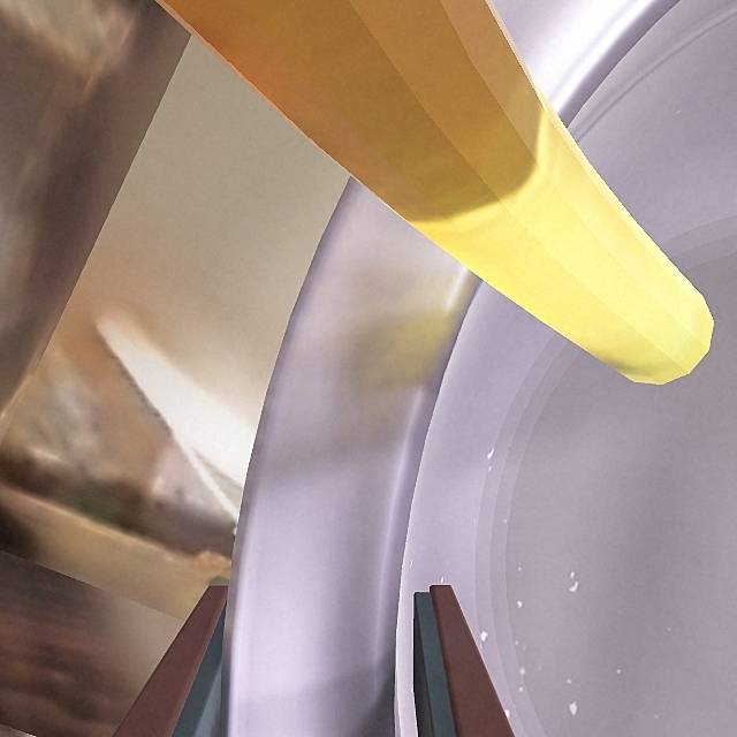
Operator: What's the depth of the surface at column 355, row 545 in this frame (inches)?
Robot: 4.9 inches
Operator: distance camera the surface at column 445, row 119
Use inches.
Robot: 2.4 inches
Operator: Quick one: depth of the orange hose at column 435, row 118 (inches)?
Robot: 2.3 inches
Operator: hey which is further back, the surface at column 439, row 475 or the surface at column 309, row 458
Robot: The surface at column 439, row 475
Operator: Estimate the camera's range to the surface at column 614, row 81. Use inches.
Robot: 6.7 inches
Operator: depth from camera for the surface at column 382, row 365
Use inches.
Robot: 5.0 inches
Operator: How far into the scene is the surface at column 175, row 705, counting from the camera (inches)?
Robot: 4.3 inches
Operator: Estimate, in the real 3D scene, the distance from the surface at column 382, row 365 to the orange hose at column 435, row 118. Use inches.
Robot: 2.8 inches
